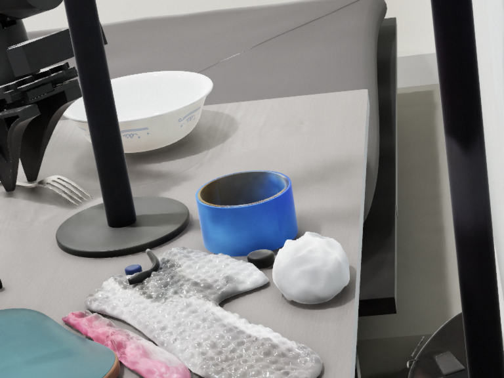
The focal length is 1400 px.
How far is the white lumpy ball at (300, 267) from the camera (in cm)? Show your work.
Physical size ≈ 5.7 cm
Edges: (273, 267), (348, 267)
Size in pixels = 348 − 273 = 75 px
Distance from the camera = focal length × physical size / size in pixels = 1400 × 5.7 / 75 = 106.4 cm
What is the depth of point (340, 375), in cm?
92.8
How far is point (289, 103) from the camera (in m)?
1.480
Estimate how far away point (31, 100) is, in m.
1.260
